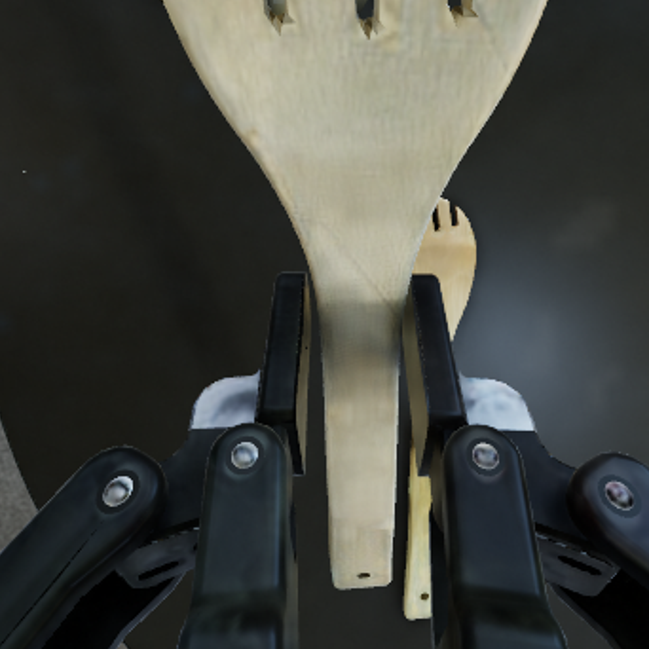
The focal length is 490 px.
Can you tell me which is farther away, the spot at (x=118, y=10) or the light wooden slotted spatula at (x=319, y=128)? The spot at (x=118, y=10)
Which of the spot at (x=255, y=319) and the spot at (x=401, y=306) is at the front, depth-wise? The spot at (x=401, y=306)
i need the depth for the spot at (x=217, y=279)
(Unit: centimetres) About 32.2 centimetres
How far from the camera would you say the spot at (x=167, y=389) is in centimetres? About 34.2 centimetres
how far away is the spot at (x=16, y=560) from the camera in this shot
(Unit: centimetres) About 7.3 centimetres
